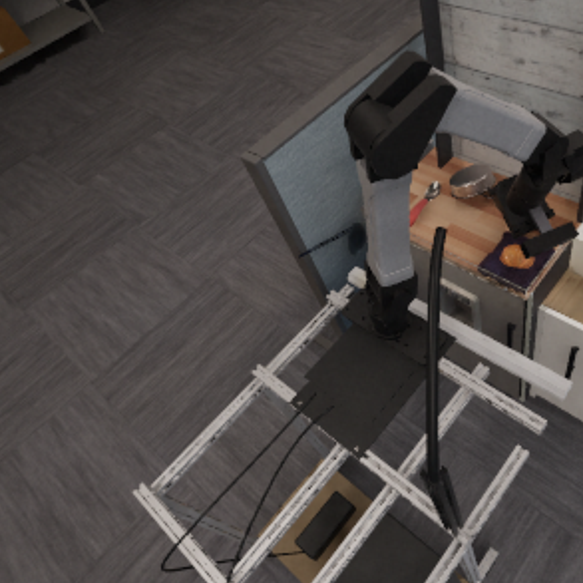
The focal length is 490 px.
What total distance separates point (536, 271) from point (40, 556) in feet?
4.758

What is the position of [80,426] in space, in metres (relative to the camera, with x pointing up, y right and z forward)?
(-0.416, -0.599, 1.692)

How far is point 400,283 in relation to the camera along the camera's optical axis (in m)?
0.732

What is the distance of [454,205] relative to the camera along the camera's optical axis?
3.243ft

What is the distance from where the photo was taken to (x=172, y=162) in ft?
8.005

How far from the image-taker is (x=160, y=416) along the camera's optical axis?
5.273ft

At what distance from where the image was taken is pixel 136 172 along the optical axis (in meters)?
2.478

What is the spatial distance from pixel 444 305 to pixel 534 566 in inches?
24.30

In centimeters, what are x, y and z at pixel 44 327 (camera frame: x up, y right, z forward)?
(-13.4, -82.8, 202.8)

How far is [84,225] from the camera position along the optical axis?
2.342 m

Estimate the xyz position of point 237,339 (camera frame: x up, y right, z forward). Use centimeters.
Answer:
(-15.8, -14.3, 168.3)

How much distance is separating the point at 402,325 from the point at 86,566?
1.110m

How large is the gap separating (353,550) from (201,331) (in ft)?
3.769

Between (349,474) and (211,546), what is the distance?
1.244ft

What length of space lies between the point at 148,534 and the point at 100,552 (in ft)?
0.418

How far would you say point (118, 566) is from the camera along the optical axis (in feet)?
4.506

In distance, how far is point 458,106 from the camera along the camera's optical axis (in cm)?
54.6

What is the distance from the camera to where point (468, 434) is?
3.985 feet
